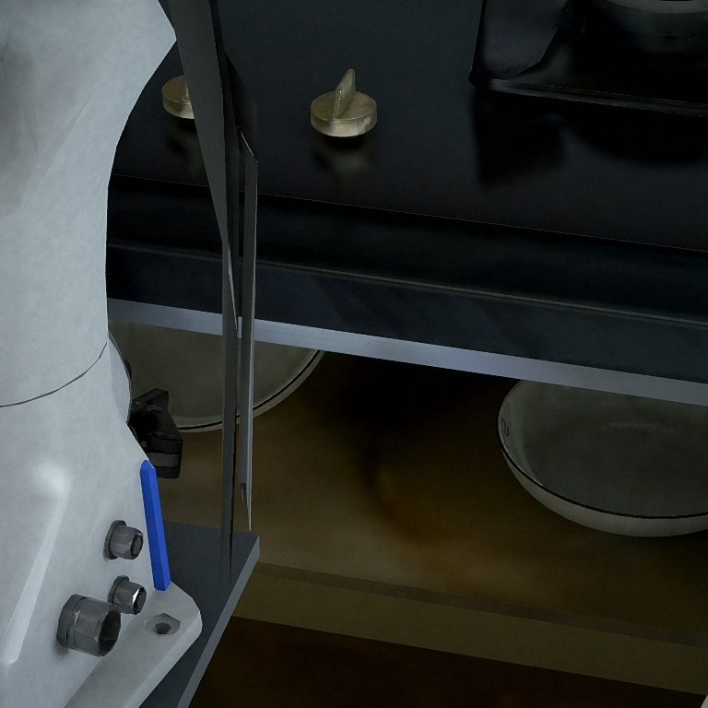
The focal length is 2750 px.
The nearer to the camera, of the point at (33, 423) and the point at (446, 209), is the point at (33, 423).
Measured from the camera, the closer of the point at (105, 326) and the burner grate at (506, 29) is the point at (105, 326).
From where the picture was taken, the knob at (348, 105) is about 5ft away.
